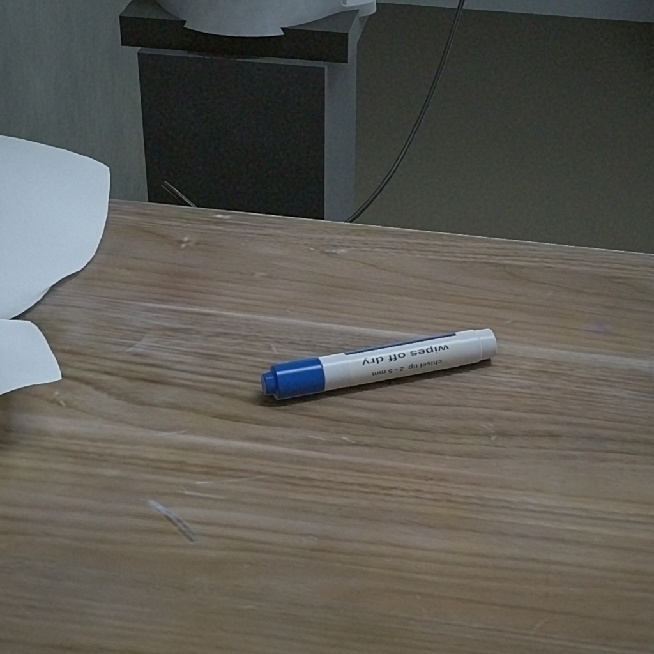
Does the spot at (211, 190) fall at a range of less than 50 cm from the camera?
No
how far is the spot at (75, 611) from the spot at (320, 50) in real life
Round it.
57 cm
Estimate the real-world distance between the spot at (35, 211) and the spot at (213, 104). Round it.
29 cm
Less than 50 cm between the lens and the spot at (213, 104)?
No
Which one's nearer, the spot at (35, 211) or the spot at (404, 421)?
The spot at (404, 421)
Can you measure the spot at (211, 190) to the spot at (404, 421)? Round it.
47 cm
